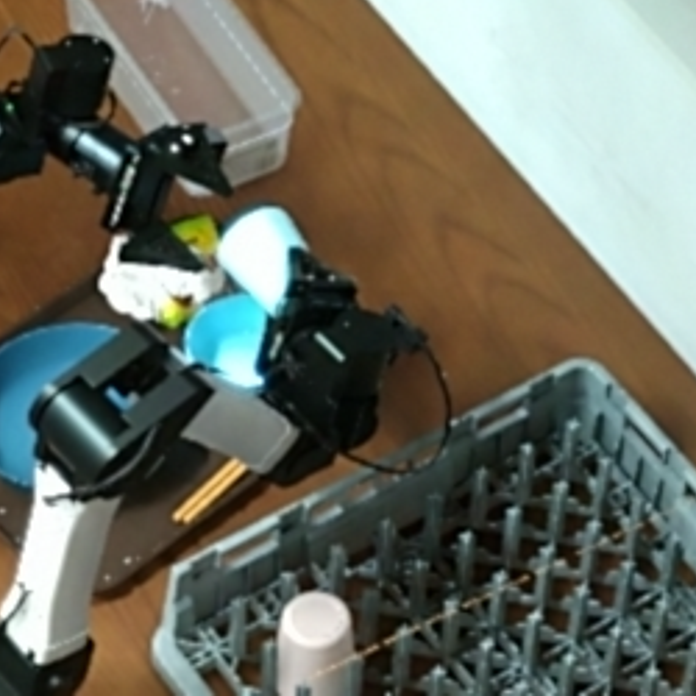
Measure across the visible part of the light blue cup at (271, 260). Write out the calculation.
True size ≈ 6.8 cm
Edge pixels: (245, 287), (297, 235)
Size in the image = sqrt((297 - 245)^2 + (287 - 235)^2) = 74 px
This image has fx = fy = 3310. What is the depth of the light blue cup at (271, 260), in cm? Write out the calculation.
Distance from the camera = focal length * true size / size in the image = 3310 * 6.8 / 74 = 304.2 cm
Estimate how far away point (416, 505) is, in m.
3.13
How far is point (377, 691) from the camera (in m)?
3.01
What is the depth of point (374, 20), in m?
3.61
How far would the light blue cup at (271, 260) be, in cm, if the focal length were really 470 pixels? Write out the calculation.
Distance from the camera = focal length * true size / size in the image = 470 * 6.8 / 74 = 43.2 cm
